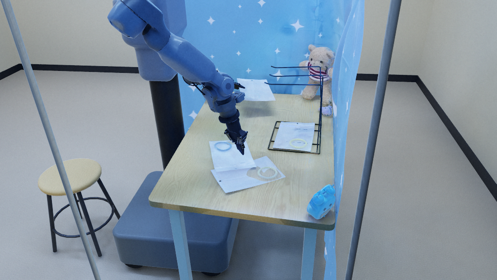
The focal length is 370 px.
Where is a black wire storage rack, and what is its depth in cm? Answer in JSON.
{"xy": [320, 133], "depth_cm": 159.8}
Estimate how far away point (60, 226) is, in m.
2.23
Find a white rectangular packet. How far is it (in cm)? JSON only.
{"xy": [250, 178], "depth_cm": 135.8}
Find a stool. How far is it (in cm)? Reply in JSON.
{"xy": [91, 174], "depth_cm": 191.2}
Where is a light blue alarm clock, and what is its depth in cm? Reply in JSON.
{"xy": [315, 205], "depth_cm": 112.8}
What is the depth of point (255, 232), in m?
2.16
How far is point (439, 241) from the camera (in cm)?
206.5
